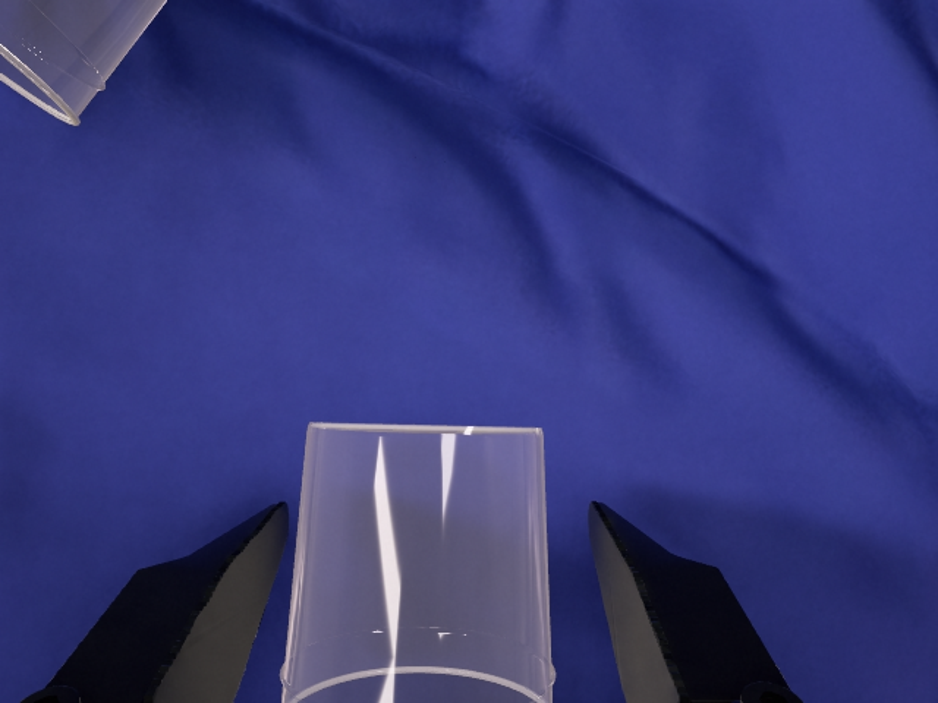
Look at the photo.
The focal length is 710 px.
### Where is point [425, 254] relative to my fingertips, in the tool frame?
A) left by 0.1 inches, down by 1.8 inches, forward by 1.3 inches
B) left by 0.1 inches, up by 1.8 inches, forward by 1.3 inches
B

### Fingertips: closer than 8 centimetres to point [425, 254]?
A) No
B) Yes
B

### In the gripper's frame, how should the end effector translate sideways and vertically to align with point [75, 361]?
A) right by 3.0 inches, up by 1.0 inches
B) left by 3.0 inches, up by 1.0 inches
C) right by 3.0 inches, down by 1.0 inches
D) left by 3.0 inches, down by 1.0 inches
B

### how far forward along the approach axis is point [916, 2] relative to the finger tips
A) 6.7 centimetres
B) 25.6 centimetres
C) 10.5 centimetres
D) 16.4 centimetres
A

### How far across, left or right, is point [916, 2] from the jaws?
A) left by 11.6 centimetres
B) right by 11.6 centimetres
B

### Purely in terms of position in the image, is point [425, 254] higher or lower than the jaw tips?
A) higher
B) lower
A

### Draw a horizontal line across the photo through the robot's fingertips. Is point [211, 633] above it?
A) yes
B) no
B

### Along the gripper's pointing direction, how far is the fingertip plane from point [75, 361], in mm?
17 millimetres

